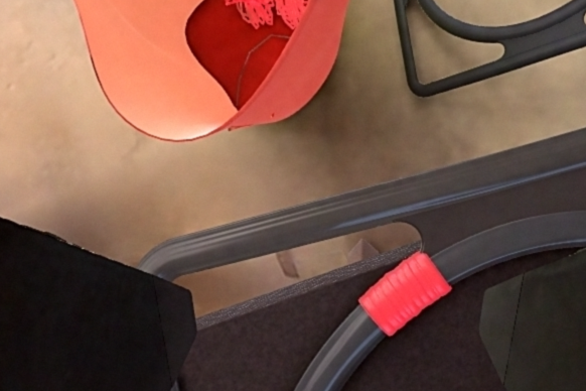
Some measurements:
How much space is there between your fingertips and pixel x=482, y=163 (cm)?
9.2 centimetres.

How far in front of the end effector tip, along its axis, is pixel x=530, y=163 (cm)?
7.0 centimetres.

sideways and vertical correction to aim the gripper at pixel x=530, y=163 (cm)?
7.3 centimetres right; 0.7 centimetres up.

